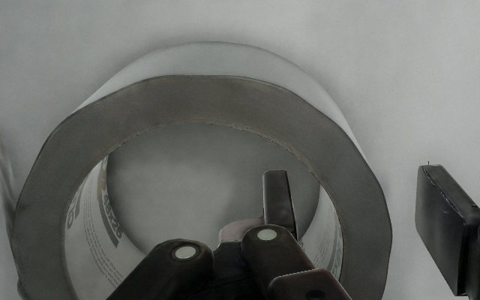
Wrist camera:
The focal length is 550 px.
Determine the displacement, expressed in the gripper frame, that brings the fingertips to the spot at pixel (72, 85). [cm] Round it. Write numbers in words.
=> Left: nine centimetres, up: three centimetres, forward: two centimetres
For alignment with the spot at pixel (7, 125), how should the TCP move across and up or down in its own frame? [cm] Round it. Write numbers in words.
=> Left: eleven centimetres, up: one centimetre
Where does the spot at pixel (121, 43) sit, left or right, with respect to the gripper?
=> Left
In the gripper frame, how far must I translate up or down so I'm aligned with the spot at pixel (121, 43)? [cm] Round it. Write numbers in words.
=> Up: four centimetres
